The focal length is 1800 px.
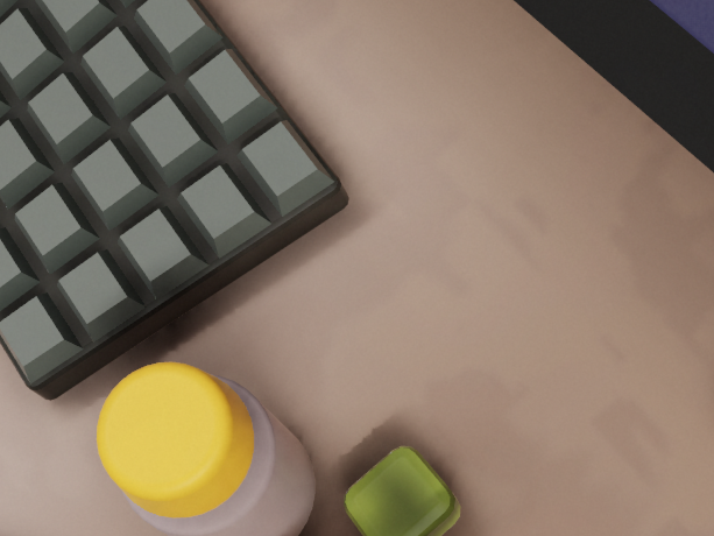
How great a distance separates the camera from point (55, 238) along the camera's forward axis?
46.3 centimetres

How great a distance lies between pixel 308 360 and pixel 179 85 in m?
0.08

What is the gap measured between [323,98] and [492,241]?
0.205 feet

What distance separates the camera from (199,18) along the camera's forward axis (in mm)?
475

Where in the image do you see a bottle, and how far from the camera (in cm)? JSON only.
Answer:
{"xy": [185, 471], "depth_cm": 38.2}

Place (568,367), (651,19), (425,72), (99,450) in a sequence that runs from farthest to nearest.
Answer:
(425,72) > (568,367) > (99,450) > (651,19)

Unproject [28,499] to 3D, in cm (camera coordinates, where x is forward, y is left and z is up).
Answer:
(46.9, 8.6, -6.0)

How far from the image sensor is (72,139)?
1.552 feet

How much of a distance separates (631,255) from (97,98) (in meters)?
0.15

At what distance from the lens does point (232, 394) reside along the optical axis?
0.40 meters

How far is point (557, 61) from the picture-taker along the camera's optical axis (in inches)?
18.86

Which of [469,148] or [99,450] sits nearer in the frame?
[99,450]

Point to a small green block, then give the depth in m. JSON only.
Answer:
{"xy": [380, 510], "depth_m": 0.433}

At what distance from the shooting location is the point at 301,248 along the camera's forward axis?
0.48 m

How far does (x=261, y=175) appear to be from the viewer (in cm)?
45.9

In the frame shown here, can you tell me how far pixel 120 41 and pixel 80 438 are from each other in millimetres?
106

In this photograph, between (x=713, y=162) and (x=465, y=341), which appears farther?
(x=465, y=341)

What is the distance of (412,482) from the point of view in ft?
1.42

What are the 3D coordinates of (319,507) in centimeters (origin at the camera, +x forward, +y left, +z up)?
(45.5, 0.9, -6.0)

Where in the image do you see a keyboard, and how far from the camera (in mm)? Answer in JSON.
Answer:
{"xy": [150, 117], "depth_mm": 469}
